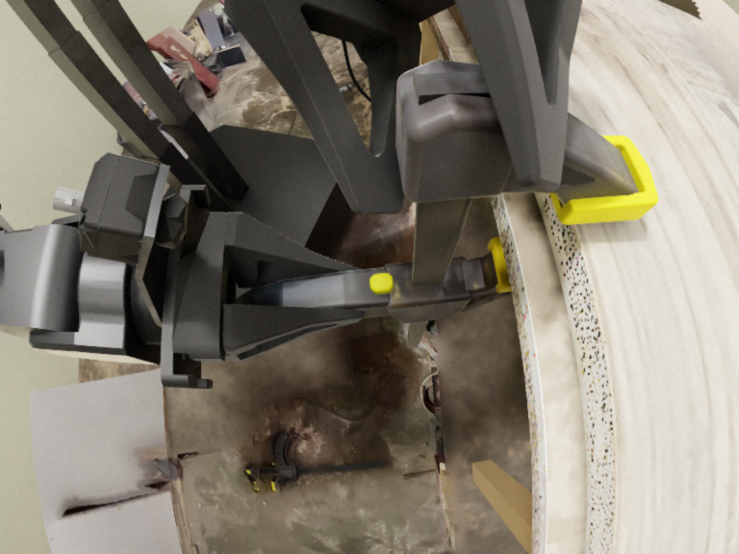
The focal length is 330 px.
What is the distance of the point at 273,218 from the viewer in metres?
0.924

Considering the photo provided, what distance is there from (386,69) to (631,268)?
10.3 centimetres

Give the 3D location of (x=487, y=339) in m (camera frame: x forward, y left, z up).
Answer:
(0.997, -0.371, -0.195)

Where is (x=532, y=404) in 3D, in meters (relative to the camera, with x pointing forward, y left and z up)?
(0.106, -0.060, -0.047)

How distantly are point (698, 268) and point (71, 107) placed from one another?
205.8 centimetres

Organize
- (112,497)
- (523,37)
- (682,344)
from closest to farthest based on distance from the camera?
(523,37), (682,344), (112,497)

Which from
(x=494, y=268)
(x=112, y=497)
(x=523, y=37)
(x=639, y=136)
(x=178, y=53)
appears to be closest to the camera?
(x=523, y=37)

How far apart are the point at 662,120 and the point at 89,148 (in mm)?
2035

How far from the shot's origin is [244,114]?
141.9 centimetres

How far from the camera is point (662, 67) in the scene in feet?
0.392

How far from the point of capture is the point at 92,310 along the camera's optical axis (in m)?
0.118

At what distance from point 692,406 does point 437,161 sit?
0.118 metres

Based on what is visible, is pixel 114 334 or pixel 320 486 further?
pixel 320 486

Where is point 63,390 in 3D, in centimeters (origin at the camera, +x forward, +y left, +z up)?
(69.9, 96.3, -35.6)

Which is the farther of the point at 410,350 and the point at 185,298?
the point at 410,350

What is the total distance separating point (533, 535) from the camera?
0.303 feet

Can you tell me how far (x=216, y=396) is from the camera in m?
1.018

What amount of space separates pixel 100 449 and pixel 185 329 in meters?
1.138

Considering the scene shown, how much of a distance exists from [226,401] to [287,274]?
3.329 feet

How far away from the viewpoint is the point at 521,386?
3.079 feet

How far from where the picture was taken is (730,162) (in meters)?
0.096

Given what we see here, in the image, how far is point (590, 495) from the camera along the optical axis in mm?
81

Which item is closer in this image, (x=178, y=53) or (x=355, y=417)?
(x=355, y=417)
